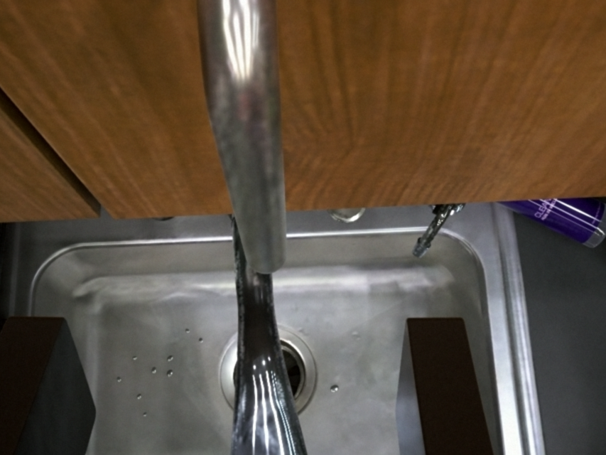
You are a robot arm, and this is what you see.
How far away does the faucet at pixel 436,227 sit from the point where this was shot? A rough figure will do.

Relative to the camera, the faucet at pixel 436,227 sits at a depth of 51 cm.

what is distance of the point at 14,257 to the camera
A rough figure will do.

In camera coordinates, the point at 14,257 has a depth of 75 cm.

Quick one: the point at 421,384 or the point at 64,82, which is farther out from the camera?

Between the point at 64,82 and the point at 421,384, the more distant from the lens is the point at 64,82.

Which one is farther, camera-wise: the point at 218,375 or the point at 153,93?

Of the point at 218,375 and the point at 153,93, the more distant from the viewpoint is the point at 218,375.

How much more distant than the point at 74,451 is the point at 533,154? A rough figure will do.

The depth of the point at 533,154 exceeds that of the point at 74,451 by 10 cm.

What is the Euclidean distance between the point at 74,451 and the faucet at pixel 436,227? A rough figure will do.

The real-world distance between the point at 74,451 and the faucet at pixel 436,227 is approximately 44 cm.

